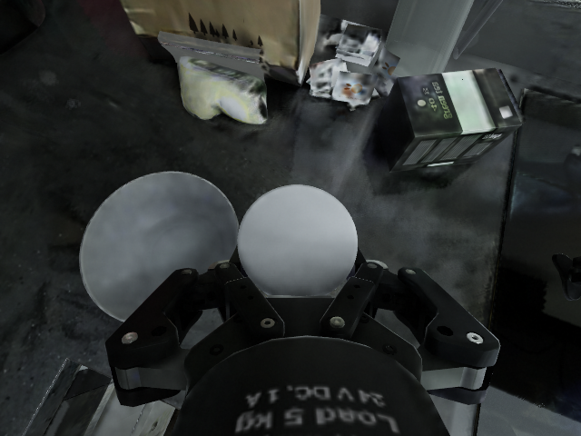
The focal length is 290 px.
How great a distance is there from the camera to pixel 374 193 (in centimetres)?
40.1

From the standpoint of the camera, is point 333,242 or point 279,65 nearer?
point 333,242

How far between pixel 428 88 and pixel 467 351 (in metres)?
0.341

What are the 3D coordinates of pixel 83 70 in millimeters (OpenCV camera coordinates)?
(-340, -242, 468)

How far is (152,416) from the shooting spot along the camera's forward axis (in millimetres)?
759

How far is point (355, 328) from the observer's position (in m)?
0.109

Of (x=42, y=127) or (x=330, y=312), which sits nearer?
(x=330, y=312)

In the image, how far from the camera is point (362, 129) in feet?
1.427

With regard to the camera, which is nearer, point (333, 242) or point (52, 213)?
point (333, 242)

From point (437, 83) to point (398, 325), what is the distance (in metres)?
0.301

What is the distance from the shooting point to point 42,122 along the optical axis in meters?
0.435

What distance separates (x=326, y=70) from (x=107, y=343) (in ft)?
1.504

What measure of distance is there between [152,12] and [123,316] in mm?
398

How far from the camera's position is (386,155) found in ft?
1.360

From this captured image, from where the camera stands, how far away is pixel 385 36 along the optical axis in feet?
1.630

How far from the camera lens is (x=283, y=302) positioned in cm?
12.6

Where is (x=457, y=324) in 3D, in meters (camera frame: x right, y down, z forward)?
(0.064, 0.041, 0.109)
